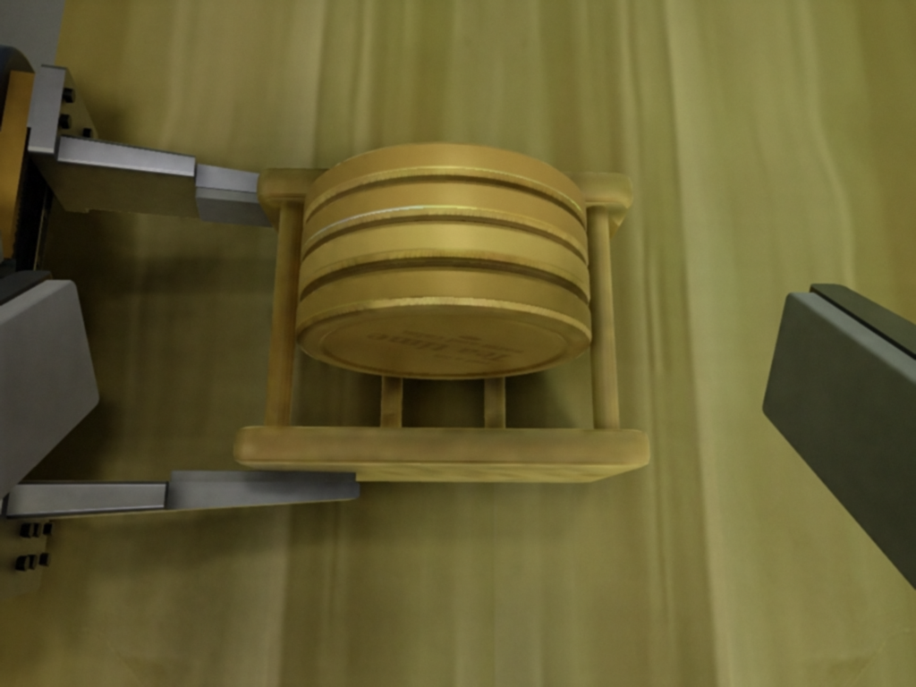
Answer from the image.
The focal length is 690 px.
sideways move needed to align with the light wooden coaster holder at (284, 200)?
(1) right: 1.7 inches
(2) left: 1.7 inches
(2)

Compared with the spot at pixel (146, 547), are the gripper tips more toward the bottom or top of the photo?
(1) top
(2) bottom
(1)

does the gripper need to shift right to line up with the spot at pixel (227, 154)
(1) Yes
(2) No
(2)

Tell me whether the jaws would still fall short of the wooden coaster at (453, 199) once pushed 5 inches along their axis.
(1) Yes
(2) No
(2)

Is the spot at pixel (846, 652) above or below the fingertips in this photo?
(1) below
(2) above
(1)

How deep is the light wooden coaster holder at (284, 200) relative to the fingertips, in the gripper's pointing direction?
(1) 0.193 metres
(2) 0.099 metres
(2)

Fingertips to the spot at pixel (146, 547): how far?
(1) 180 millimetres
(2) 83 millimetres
(1)

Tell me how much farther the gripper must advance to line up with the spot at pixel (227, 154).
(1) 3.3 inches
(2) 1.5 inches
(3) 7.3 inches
(3)

